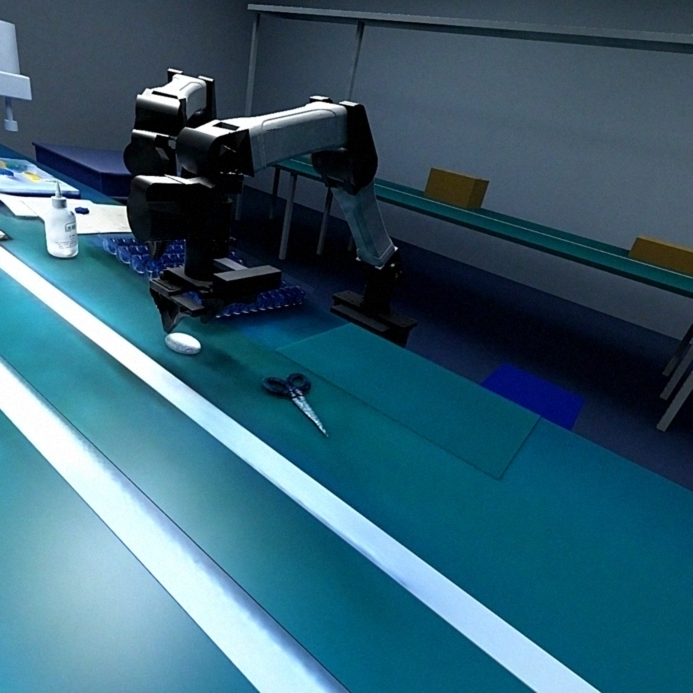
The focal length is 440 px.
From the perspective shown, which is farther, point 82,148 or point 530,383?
point 82,148

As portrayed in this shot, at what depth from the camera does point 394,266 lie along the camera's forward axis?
89.8 cm

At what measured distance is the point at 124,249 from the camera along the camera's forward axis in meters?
0.924

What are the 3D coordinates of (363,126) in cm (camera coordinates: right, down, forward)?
(2.6, -32.8, 64.8)

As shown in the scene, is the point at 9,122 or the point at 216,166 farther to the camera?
the point at 9,122

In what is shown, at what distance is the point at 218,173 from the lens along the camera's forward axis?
510 mm

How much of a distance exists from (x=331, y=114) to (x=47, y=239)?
2.124ft

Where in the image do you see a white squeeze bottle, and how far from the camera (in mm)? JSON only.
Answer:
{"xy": [67, 243], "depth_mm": 886}

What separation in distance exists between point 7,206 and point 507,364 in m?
1.617

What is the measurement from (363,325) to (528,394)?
0.811 metres

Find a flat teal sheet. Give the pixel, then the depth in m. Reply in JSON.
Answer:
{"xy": [433, 396], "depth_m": 0.705}

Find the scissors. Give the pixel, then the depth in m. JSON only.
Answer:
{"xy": [289, 383], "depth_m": 0.643}

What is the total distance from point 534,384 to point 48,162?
7.352 ft

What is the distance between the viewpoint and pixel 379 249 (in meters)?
0.858

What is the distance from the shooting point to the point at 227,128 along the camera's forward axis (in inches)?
21.45

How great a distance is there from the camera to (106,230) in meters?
1.104

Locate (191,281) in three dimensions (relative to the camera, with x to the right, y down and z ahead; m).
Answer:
(-0.203, -0.085, 0.570)

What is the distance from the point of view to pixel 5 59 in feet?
3.900

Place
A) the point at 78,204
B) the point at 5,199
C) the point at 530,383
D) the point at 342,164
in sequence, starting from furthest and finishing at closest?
the point at 530,383 > the point at 78,204 > the point at 5,199 > the point at 342,164

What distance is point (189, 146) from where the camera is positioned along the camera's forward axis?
20.18 inches
